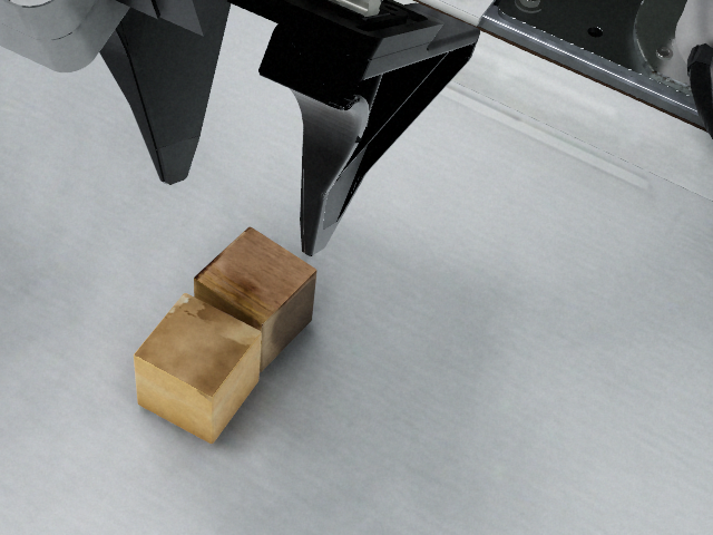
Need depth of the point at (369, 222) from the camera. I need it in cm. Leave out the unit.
46.7
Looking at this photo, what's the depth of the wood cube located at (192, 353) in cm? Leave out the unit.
39.0
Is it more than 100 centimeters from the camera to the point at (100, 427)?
No
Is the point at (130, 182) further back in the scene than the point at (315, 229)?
Yes
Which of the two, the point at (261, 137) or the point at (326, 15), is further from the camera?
point at (261, 137)
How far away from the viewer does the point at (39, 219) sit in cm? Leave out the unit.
45.5
